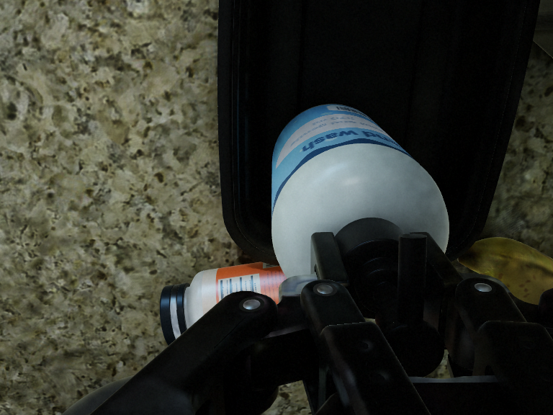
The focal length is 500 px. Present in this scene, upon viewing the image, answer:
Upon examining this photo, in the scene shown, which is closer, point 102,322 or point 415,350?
point 415,350

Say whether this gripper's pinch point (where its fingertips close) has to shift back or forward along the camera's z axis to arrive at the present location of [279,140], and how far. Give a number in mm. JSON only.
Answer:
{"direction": "forward", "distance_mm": 93}

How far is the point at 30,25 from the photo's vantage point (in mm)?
282

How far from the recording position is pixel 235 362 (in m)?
0.119

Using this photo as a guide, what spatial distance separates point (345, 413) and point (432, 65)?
24.9cm

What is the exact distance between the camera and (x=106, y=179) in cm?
31.1

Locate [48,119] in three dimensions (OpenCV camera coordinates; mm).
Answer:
(-137, -53, 299)

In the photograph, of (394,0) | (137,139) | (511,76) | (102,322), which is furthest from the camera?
(102,322)

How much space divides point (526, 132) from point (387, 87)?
0.092 metres

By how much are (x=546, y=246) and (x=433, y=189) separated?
201mm

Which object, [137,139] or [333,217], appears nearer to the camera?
[333,217]

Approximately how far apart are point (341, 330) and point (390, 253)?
5.4 cm

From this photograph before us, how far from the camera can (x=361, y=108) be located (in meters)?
0.295

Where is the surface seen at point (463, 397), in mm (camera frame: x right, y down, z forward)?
(34, 34, 90)

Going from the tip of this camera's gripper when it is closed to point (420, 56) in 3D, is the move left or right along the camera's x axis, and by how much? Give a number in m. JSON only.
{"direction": "right", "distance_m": 0.052}

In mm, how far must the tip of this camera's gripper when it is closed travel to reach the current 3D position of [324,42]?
157

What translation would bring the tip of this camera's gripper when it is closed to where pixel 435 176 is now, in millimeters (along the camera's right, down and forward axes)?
(67, -36, 139)

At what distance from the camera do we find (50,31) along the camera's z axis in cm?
28.3

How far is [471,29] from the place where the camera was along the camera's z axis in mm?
271

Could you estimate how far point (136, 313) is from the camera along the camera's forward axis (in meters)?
0.342

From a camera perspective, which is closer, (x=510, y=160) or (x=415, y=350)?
(x=415, y=350)

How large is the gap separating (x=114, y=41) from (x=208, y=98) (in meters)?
0.061

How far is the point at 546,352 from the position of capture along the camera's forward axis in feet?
0.302

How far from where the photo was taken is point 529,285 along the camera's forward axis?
0.985 ft

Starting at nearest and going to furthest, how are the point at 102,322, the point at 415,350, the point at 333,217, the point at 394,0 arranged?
1. the point at 415,350
2. the point at 333,217
3. the point at 394,0
4. the point at 102,322

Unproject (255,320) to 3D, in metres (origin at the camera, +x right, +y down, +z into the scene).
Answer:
(-0.005, 0.025, 0.112)
